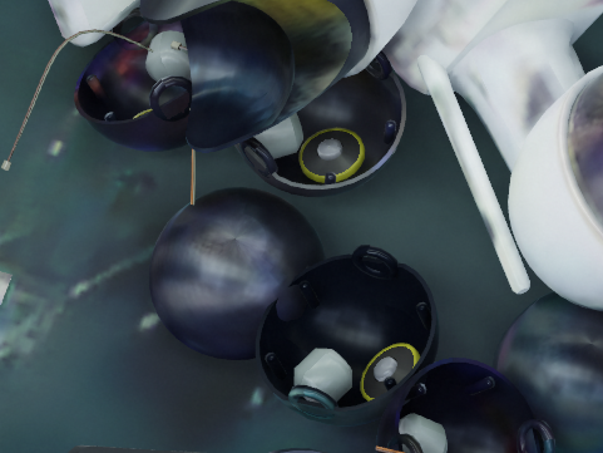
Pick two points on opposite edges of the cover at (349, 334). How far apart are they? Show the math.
True size ≈ 9.1 cm
Endpoints: (284, 404), (411, 268)
Size in the image = sqrt((411 - 284)^2 + (404 - 268)^2) = 186 px
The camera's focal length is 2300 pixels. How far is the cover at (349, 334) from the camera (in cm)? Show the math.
Distance = focal length * true size / size in the image = 2300 * 9.1 / 186 = 112.5 cm
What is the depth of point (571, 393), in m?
1.094
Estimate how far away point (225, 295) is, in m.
1.114
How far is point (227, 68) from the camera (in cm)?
111.9
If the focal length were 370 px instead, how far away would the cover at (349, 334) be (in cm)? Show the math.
Distance = focal length * true size / size in the image = 370 * 9.1 / 186 = 18.1 cm
